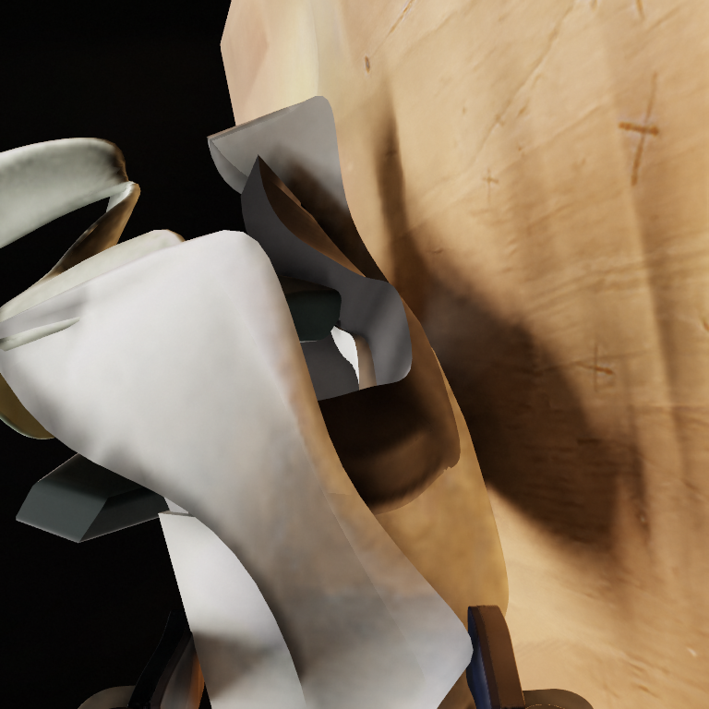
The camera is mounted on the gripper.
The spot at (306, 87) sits 41 centimeters from the camera.
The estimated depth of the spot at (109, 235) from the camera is 16 centimeters.
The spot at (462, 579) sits 20 centimeters from the camera.
